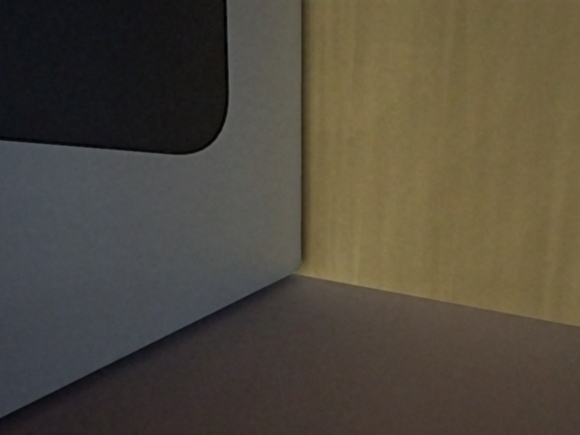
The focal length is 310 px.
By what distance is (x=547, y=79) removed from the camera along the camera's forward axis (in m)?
0.07

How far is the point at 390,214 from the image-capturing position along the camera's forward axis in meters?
0.09

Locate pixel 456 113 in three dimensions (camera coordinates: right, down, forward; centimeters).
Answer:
(4.2, -2.6, 7.6)

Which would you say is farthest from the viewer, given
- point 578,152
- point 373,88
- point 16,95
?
point 373,88

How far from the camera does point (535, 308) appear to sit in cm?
7.1

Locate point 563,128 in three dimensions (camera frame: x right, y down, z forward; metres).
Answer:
(0.059, -0.019, 0.065)

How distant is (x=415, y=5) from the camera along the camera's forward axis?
0.08 meters

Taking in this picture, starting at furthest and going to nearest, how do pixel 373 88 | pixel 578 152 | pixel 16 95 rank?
pixel 373 88 → pixel 578 152 → pixel 16 95

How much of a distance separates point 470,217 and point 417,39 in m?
0.05

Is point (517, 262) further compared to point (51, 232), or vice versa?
point (517, 262)

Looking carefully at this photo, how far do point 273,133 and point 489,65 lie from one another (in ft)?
0.18

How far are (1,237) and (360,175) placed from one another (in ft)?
0.26

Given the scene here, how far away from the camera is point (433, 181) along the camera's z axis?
0.08m

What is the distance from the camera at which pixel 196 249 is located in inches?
2.59

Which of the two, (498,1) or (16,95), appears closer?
(16,95)

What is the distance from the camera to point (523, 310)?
72 mm

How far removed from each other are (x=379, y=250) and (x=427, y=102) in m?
0.04

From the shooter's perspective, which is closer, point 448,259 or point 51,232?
point 51,232

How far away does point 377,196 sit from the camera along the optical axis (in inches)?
3.49

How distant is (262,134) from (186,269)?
0.130 ft

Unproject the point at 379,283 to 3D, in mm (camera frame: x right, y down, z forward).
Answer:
(27, 20, 91)

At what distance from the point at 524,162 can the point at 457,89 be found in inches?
0.92

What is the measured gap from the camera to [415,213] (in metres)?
0.08
